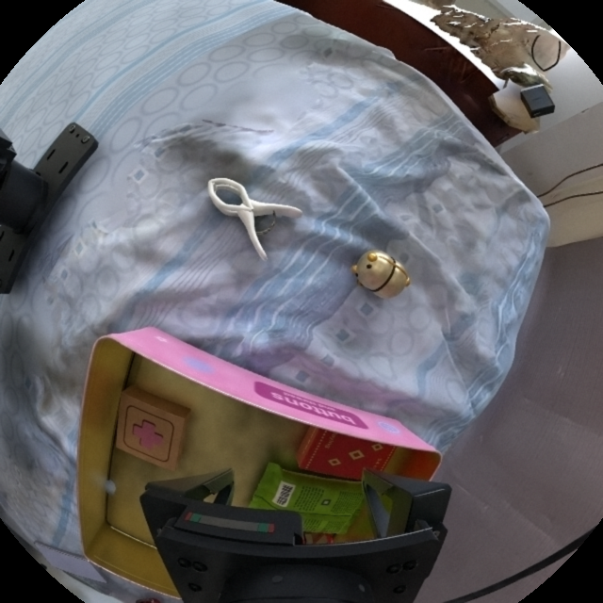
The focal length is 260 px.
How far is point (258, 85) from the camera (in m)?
0.208
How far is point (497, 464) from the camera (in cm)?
19.5
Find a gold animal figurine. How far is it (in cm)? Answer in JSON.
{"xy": [370, 268], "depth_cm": 19.4}
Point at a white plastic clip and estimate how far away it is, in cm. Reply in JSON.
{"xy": [248, 209], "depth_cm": 19.1}
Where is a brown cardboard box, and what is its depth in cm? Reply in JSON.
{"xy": [144, 415], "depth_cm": 16.6}
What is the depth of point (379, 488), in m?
0.110
